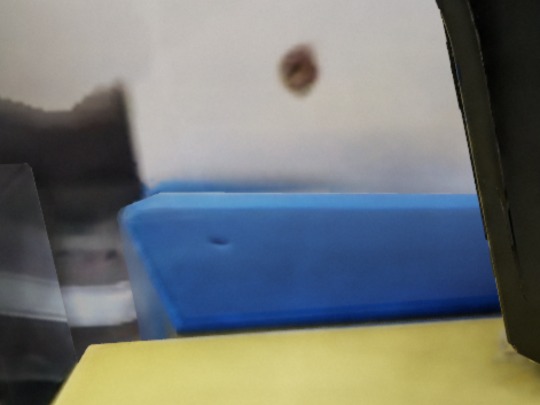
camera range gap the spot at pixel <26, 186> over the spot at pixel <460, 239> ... 0.041 m
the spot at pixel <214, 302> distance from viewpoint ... 0.209 m
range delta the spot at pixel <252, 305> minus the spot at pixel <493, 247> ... 0.057 m
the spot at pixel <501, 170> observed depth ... 0.142 m
